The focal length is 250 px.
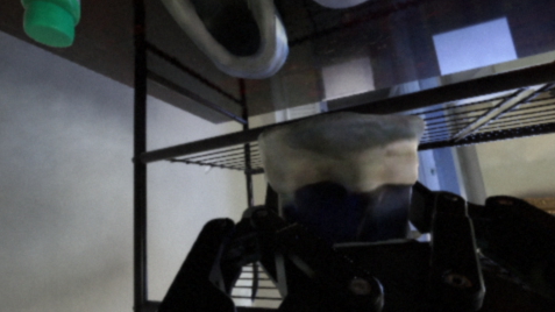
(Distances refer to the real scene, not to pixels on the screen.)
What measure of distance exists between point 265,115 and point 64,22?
1.256 m

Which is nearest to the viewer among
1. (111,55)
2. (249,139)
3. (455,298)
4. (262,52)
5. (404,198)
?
(455,298)

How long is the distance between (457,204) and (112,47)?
0.380 meters

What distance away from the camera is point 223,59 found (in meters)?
0.213

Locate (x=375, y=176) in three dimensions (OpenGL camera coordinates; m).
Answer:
(0.042, -0.009, -0.105)

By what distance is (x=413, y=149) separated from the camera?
0.375 ft

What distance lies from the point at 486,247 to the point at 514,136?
0.412 meters

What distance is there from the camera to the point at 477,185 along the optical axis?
3.579 ft

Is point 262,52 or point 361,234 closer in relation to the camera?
point 361,234

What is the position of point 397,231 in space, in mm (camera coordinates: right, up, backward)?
(53, -33, -109)

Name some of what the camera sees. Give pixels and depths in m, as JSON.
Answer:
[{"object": "black metal shoe rack", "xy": [512, 77], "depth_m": 0.172}]

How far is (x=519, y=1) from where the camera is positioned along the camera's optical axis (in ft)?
0.983

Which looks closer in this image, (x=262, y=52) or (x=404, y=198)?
(x=404, y=198)

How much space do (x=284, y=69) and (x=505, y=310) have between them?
1.268 ft

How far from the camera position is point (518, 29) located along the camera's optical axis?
0.358m

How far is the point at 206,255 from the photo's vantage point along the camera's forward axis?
0.091 metres

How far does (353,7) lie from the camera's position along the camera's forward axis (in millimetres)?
281

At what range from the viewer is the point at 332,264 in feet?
0.243
